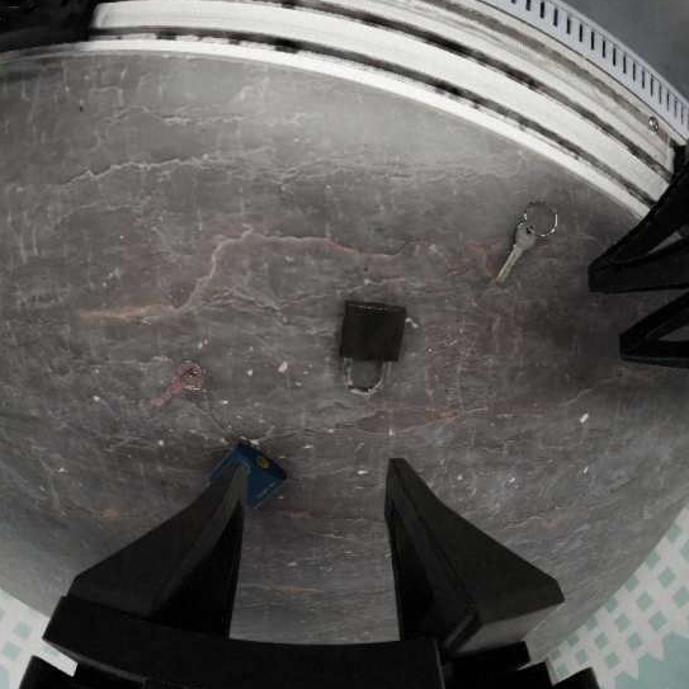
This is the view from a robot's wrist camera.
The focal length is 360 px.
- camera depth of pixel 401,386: 0.21 meters.
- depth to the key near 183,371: 0.19 meters.
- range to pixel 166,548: 0.07 meters.
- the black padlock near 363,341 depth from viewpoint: 0.19 meters.
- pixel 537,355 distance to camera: 0.21 meters.
